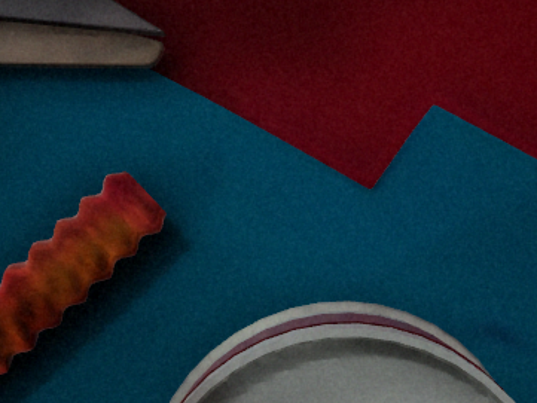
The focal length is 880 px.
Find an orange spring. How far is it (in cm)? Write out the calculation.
Pixel: (12, 307)
Edge pixels: (4, 272), (53, 327)
Size in pixels = sqrt((53 - 4)^2 + (327 - 272)^2) = 74 px
Physical size ≈ 1.4 cm
Depth = focal length * physical size / size in pixels = 880 * 1.4 / 74 = 16.6 cm
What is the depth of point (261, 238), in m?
0.184
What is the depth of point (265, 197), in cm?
18.5
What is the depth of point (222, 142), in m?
0.186
